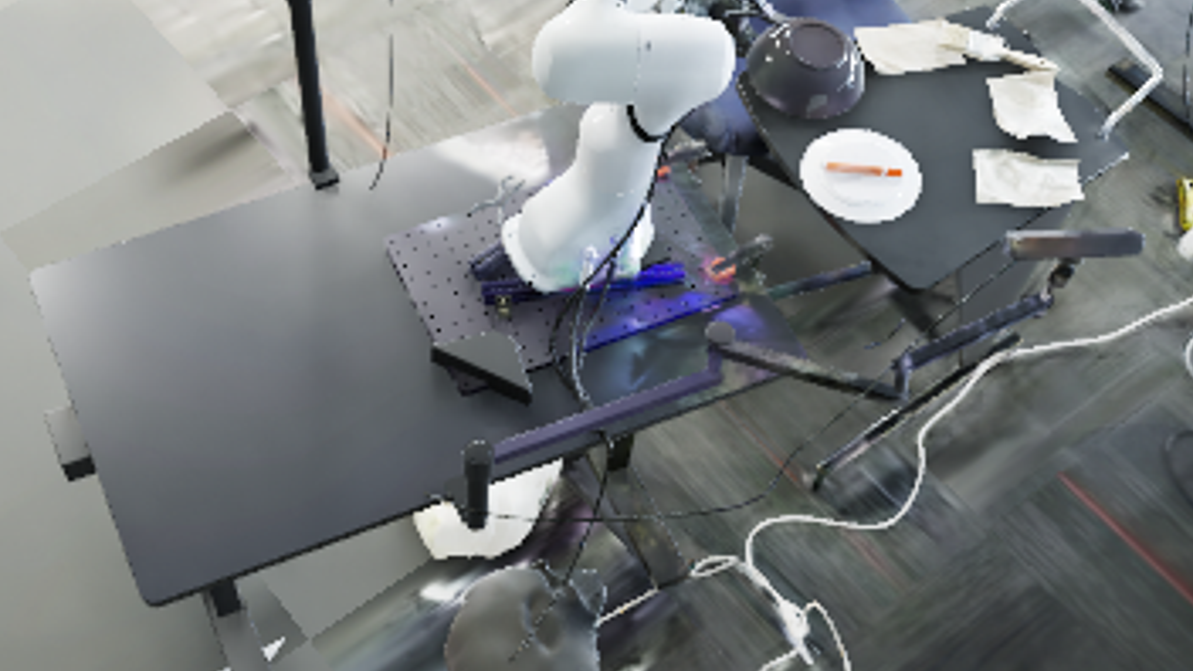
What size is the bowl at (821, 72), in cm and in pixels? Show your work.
Physical span ≈ 19.2 cm
Edge pixels: (745, 67), (864, 67)
Span in pixels = 864 - 745 = 119 px
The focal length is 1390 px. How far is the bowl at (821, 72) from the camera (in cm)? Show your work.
Depth = focal length · physical span / span in pixels = 1390 · 19.2 / 119 = 224.3 cm
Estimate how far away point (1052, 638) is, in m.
2.655
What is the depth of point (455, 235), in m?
2.112
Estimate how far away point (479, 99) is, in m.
3.264
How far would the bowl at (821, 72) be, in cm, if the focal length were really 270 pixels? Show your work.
Depth = focal length · physical span / span in pixels = 270 · 19.2 / 119 = 43.6 cm
